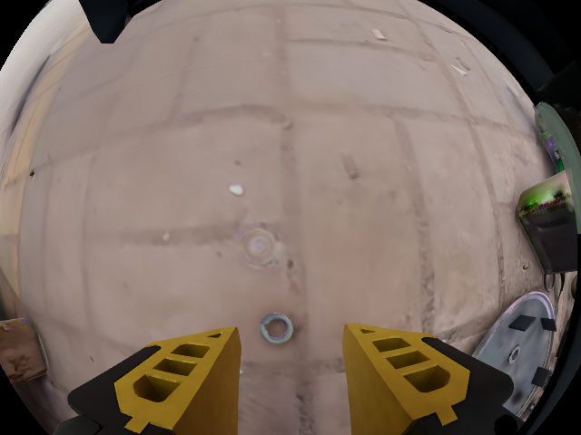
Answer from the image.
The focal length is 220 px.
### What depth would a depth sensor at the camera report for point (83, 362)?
About 0.127 metres

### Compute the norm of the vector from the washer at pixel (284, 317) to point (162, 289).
About 0.094 metres

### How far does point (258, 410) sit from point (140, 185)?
About 0.207 metres

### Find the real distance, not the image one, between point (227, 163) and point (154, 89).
About 0.135 metres

